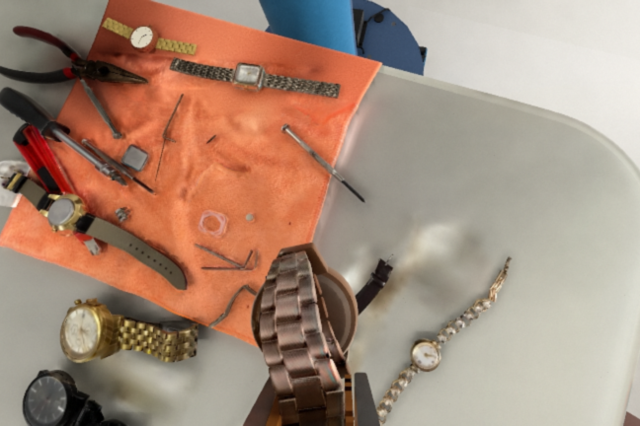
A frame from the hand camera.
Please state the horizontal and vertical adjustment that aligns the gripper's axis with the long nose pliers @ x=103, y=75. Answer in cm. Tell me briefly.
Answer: Move 22.3 centimetres left and 18.9 centimetres up.
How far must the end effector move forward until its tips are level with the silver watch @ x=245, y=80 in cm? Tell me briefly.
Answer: 17.3 centimetres ahead.
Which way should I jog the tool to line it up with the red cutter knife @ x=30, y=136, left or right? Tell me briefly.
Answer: For the red cutter knife @ x=30, y=136, it's left.
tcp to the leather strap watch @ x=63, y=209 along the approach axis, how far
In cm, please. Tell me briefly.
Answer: It's 15.5 centimetres.
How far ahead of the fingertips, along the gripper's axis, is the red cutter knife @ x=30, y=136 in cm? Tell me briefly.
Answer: Roughly 18.2 centimetres ahead of the tips.
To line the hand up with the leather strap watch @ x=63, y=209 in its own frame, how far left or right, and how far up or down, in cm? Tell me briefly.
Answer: Go 23.3 centimetres left and 5.9 centimetres up.
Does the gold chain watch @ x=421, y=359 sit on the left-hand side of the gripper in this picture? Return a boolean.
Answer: false
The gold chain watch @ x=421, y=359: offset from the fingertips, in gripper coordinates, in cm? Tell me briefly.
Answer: It's 6.8 centimetres right, 5.6 centimetres down and 12.5 centimetres forward.
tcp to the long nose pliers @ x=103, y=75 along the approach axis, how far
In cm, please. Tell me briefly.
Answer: That'd be 18.7 centimetres.
